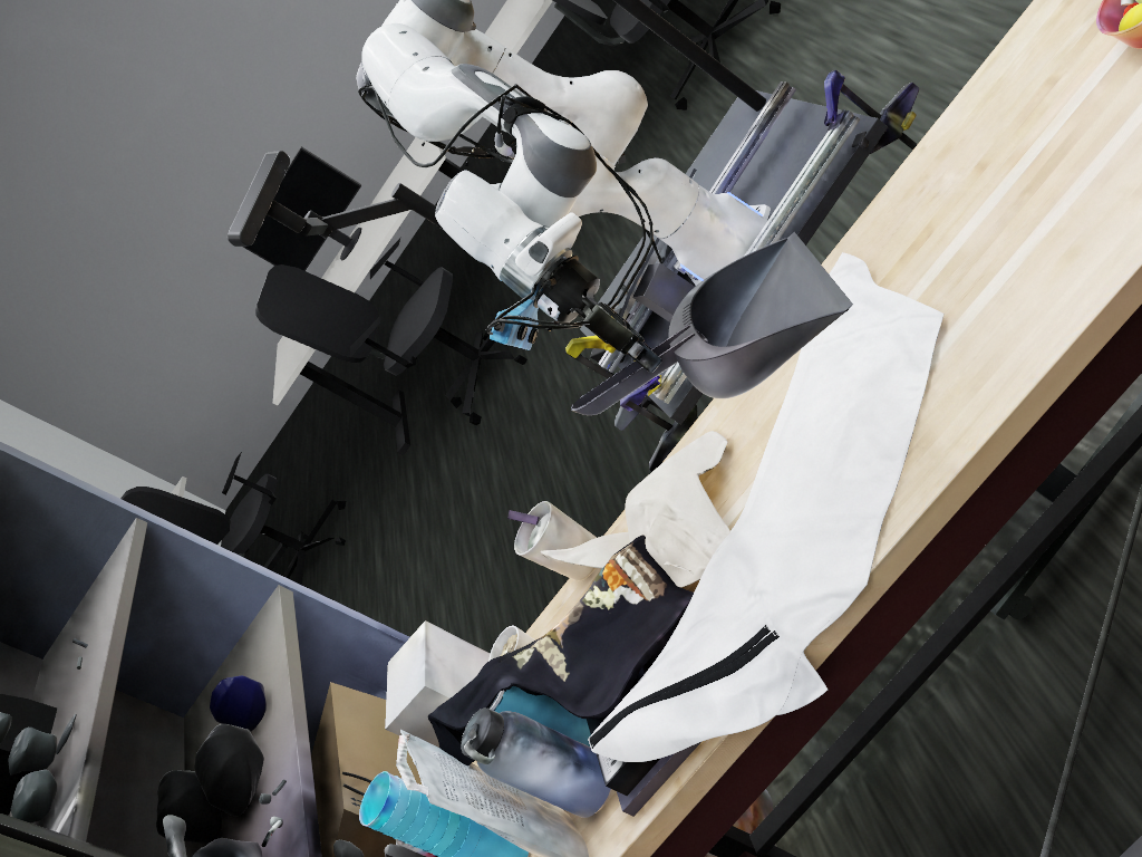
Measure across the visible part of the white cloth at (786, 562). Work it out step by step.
Physical size ≈ 65.5 cm
Edges: (691, 746), (921, 302)
Size in pixels = √((921 − 691)² + (746 − 302)²) = 500 px
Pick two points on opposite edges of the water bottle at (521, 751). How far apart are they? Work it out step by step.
Physical size ≈ 22.1 cm
Edges: (466, 727), (611, 792)
Size in pixels = √((611 − 466)² + (792 − 727)²) = 159 px
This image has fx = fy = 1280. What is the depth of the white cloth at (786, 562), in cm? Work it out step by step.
Distance from the camera = focal length × physical size / size in pixels = 1280 × 65.5 / 500 = 167.7 cm
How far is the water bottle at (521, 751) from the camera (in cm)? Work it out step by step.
Distance from the camera = focal length × physical size / size in pixels = 1280 × 22.1 / 159 = 177.9 cm
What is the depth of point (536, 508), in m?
2.140
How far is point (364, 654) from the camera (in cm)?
296.2
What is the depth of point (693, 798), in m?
1.654
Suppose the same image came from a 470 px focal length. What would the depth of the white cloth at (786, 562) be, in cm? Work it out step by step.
Distance from the camera = focal length × physical size / size in pixels = 470 × 65.5 / 500 = 61.6 cm
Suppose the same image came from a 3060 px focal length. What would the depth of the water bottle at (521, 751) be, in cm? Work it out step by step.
Distance from the camera = focal length × physical size / size in pixels = 3060 × 22.1 / 159 = 425.3 cm
